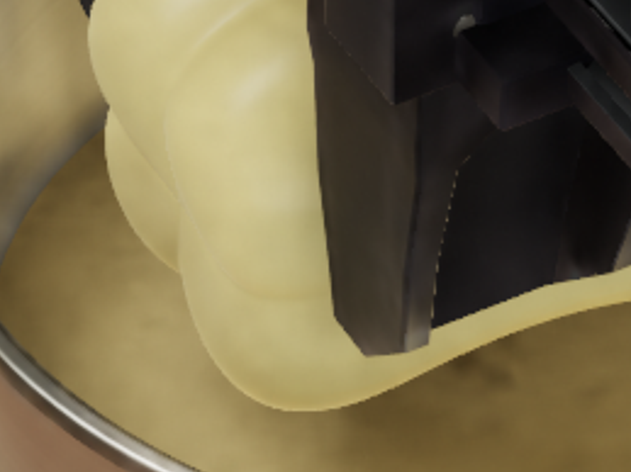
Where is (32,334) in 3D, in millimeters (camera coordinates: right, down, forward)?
(-24, 8, 478)

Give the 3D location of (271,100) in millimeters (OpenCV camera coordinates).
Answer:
(-3, -10, 433)

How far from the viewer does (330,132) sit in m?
0.422

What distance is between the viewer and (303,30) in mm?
436

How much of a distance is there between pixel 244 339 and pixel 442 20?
0.053 m

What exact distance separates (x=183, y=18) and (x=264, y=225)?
0.060 ft

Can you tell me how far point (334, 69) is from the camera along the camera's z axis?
0.416 metres

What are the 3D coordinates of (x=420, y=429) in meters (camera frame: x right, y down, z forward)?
(0.009, 0.016, 0.471)

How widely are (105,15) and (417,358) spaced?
0.036 meters

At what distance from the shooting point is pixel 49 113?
0.491 m

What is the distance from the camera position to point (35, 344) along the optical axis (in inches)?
18.77

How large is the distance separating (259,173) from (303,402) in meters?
0.024

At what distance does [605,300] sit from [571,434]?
2.0cm

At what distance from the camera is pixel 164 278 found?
1.583 feet

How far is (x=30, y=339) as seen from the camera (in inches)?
18.78

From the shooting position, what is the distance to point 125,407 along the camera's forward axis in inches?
18.57

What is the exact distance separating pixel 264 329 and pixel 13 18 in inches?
1.94

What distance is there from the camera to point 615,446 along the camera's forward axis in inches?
18.49
